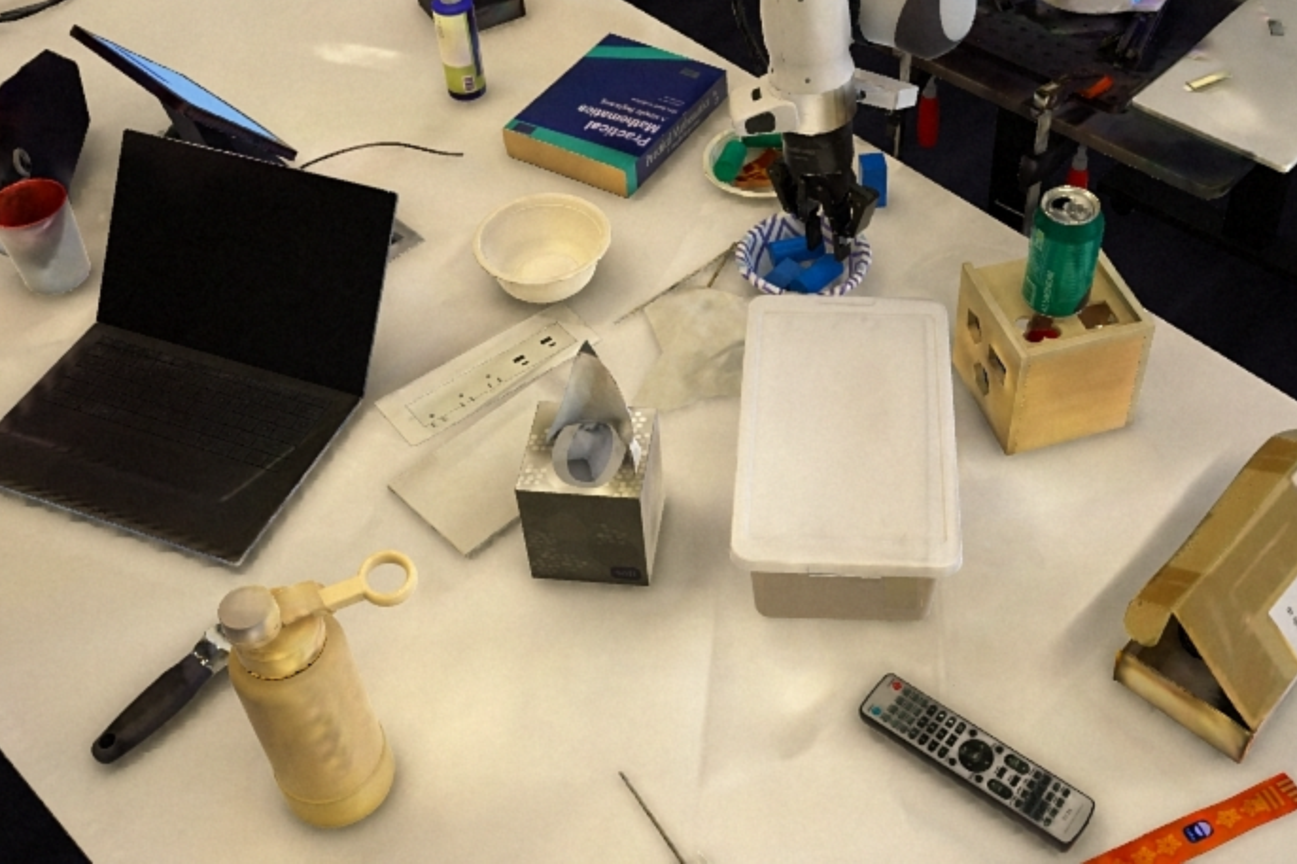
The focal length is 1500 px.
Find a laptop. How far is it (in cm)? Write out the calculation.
Position in the image: (222, 331)
Endpoints: (126, 531), (251, 157)
Size in the image = sqrt((251 - 126)^2 + (531 - 157)^2) = 394 px
Real size ≈ 40.8 cm
Depth = focal length * real size / size in the image = 1500 * 40.8 / 394 = 155.3 cm
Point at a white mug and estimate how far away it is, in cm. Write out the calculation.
Position in the image: (50, 256)
Endpoints: (13, 185), (49, 294)
Size in the image = sqrt((49 - 13)^2 + (294 - 185)^2) = 115 px
Real size ≈ 12.9 cm
Depth = focal length * real size / size in the image = 1500 * 12.9 / 115 = 168.3 cm
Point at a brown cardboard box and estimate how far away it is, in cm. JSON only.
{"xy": [1262, 577], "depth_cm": 126.3}
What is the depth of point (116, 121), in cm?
196.3
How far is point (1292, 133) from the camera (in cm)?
159.7
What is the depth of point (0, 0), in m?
2.193
